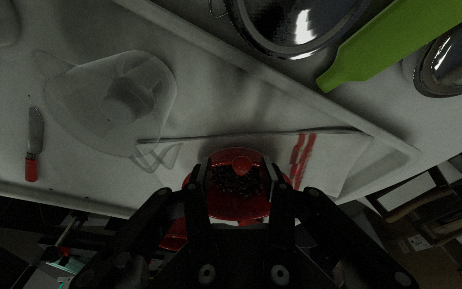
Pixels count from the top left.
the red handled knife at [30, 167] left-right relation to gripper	left
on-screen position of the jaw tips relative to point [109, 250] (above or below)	above
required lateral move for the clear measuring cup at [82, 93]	left
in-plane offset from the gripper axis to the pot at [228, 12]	left by 6 mm / up by 119 mm
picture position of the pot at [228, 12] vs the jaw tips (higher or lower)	higher
